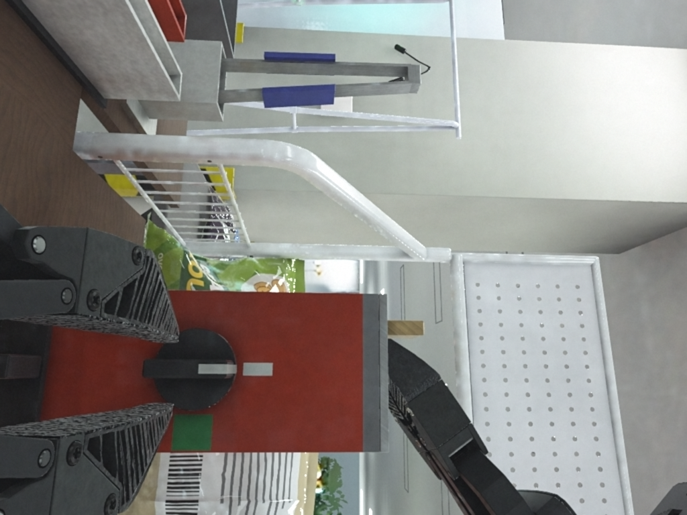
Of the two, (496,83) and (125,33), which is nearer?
(125,33)

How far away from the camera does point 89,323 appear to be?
14.3 centimetres

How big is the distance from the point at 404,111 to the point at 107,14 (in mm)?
1678

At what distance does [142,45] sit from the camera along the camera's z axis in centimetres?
28.1

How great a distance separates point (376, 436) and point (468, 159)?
169.9cm

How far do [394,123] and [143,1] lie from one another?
1.622m

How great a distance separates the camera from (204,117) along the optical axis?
1.399 feet

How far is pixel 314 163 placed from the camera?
1.190ft

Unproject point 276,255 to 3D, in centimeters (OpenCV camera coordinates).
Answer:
(-8.0, -0.2, 58.8)

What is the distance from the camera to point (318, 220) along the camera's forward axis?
2064 millimetres

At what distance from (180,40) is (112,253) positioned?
26.9 cm

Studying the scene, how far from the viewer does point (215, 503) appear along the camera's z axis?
0.420 meters

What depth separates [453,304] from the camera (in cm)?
59.3

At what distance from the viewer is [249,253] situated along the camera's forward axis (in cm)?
58.4

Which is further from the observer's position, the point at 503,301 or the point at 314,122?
the point at 314,122

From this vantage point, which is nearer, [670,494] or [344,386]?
[344,386]

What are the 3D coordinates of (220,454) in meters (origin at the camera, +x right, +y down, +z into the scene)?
(-0.109, 0.174, 0.434)
